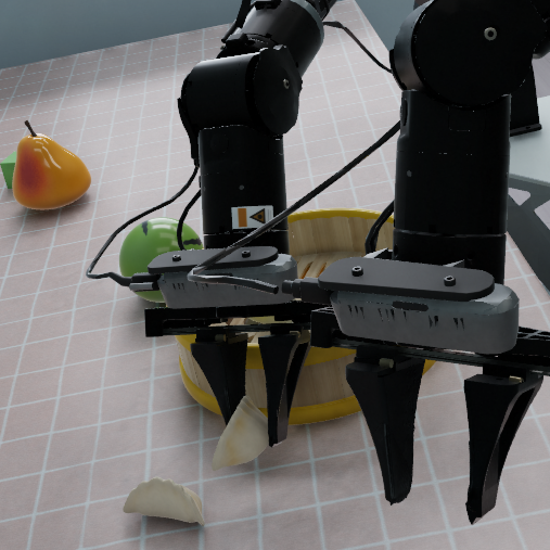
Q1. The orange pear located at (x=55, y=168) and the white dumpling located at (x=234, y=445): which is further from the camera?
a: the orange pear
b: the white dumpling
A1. a: the orange pear

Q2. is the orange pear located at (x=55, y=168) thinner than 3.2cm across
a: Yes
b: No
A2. b: No

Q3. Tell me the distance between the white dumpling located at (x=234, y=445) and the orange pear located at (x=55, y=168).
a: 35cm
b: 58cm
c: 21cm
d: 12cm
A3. b: 58cm

